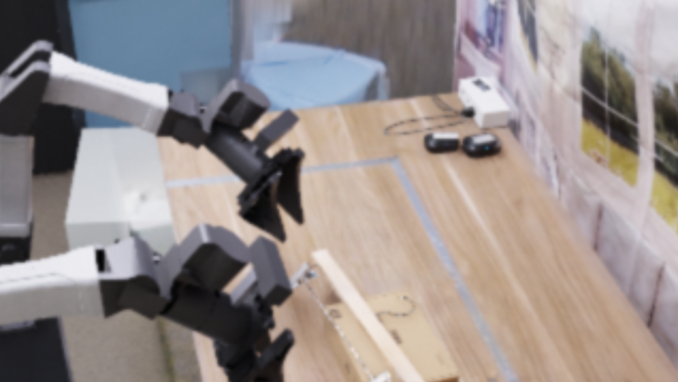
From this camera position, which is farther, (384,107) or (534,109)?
(384,107)

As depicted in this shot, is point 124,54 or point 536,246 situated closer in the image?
point 536,246

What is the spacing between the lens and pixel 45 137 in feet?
10.978

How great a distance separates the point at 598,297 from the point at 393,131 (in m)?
0.600

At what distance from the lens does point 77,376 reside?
2.705m

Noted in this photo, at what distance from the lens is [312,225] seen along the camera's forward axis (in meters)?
1.886

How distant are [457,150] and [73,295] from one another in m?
1.158

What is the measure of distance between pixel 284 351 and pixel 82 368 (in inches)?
67.43

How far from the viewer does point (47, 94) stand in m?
1.465

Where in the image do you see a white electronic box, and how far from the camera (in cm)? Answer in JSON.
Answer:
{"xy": [470, 94], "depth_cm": 219.4}

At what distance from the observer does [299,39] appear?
11.238 feet

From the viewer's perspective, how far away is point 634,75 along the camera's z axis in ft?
5.140

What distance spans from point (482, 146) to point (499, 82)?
0.245 meters

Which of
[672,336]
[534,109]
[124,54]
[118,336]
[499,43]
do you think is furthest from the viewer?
[124,54]

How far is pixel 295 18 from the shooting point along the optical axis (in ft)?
11.078

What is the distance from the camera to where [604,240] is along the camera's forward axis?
181.3 centimetres

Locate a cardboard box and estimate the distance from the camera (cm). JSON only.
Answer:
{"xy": [429, 353], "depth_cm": 153.6}

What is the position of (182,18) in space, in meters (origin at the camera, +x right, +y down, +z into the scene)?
(-0.499, -0.550, 3.241)

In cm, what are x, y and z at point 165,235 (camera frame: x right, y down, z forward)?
(-51.4, 13.2, 298.7)
